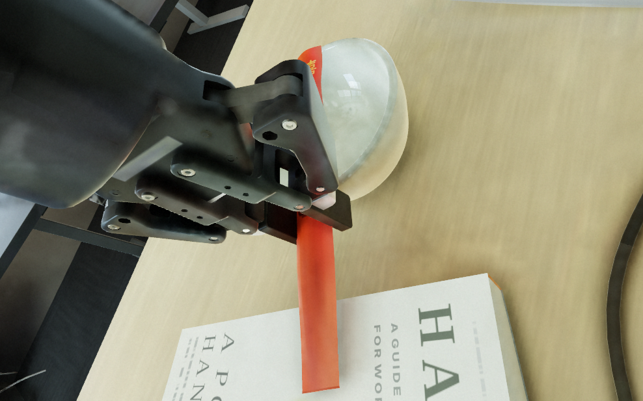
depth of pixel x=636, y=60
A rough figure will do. 22 cm.
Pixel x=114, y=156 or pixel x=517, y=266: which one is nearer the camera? Pixel x=114, y=156.
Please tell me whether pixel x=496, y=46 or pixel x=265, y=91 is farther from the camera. Pixel x=496, y=46.
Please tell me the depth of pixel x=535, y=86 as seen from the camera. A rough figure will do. 26 cm.
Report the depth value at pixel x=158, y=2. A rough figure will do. 64 cm.
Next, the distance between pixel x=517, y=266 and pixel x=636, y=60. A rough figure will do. 14 cm.
